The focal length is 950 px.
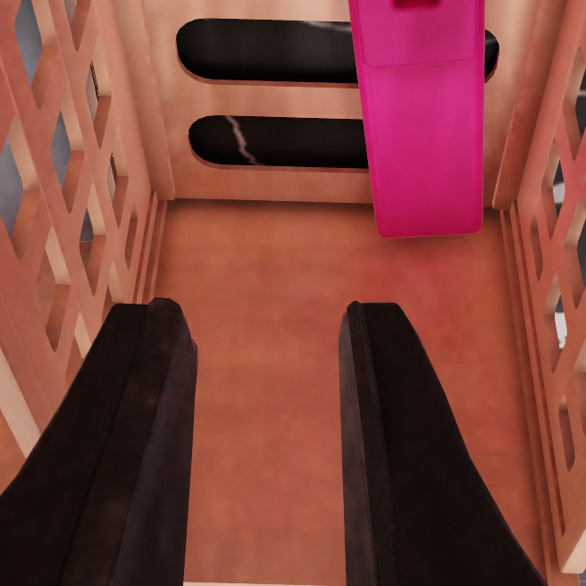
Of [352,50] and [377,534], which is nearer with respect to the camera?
[377,534]

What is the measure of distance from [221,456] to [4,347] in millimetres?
74

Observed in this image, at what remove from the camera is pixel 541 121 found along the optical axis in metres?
0.18

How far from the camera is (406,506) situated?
7.6 centimetres

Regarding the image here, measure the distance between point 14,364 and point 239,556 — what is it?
0.07 metres

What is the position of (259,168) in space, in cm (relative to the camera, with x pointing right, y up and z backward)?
(-0.7, 2.7, -20.3)

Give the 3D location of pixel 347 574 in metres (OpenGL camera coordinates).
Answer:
(0.006, -0.030, -0.102)

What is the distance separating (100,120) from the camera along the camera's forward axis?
6.40 inches

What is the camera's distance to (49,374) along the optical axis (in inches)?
5.18

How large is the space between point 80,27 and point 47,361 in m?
0.05

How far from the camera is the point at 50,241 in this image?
134 mm

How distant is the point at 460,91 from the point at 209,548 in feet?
0.30

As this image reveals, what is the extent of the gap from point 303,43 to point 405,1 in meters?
0.04

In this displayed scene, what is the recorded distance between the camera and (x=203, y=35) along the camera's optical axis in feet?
0.59

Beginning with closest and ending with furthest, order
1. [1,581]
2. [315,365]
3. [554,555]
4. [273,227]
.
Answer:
1. [1,581]
2. [554,555]
3. [315,365]
4. [273,227]

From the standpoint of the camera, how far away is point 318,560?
0.17 meters

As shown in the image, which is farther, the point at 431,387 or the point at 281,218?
the point at 281,218

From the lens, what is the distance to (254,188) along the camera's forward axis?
20.7 cm

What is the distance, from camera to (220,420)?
0.18 m

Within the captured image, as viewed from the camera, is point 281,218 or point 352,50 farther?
point 281,218

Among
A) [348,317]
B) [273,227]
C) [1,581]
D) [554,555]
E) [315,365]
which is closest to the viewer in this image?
[1,581]

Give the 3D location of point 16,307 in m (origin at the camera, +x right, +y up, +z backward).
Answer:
(-0.033, -0.002, -0.116)
